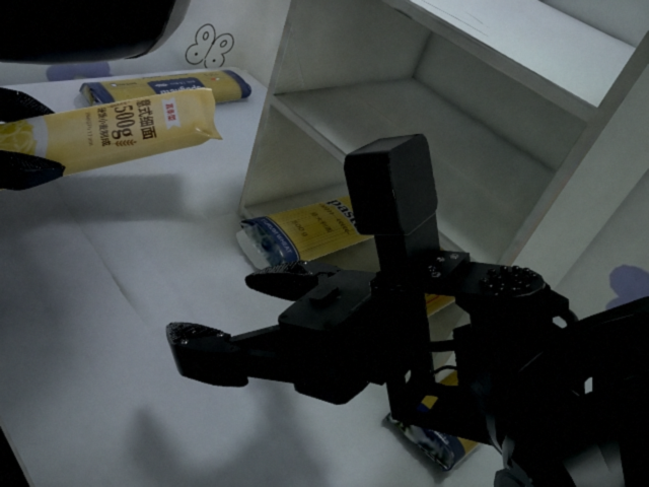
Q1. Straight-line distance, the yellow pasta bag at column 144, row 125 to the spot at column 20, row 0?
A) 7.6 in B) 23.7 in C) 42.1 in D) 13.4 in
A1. D

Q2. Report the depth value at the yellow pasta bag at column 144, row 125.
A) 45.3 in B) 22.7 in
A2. B

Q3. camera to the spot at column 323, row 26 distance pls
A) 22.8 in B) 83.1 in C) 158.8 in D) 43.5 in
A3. A

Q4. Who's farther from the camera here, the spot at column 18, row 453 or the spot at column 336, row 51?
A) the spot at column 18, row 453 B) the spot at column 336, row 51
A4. B

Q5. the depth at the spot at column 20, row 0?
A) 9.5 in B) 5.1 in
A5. A

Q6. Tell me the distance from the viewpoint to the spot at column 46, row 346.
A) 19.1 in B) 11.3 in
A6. A

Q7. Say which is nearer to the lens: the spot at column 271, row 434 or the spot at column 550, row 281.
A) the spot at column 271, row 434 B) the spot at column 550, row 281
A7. A

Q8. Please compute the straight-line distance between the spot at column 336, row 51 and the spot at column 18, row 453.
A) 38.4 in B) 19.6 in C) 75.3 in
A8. B

